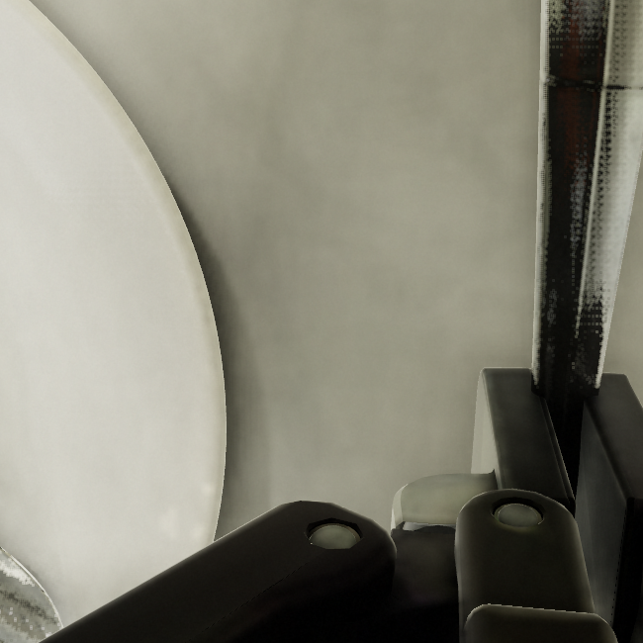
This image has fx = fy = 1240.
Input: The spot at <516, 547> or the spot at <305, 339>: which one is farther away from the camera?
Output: the spot at <305, 339>
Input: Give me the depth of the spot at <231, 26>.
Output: 18.8 cm
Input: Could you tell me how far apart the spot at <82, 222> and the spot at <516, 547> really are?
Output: 9.3 cm
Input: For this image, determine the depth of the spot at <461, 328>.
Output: 20.3 cm
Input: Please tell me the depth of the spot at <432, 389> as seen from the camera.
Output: 20.6 cm
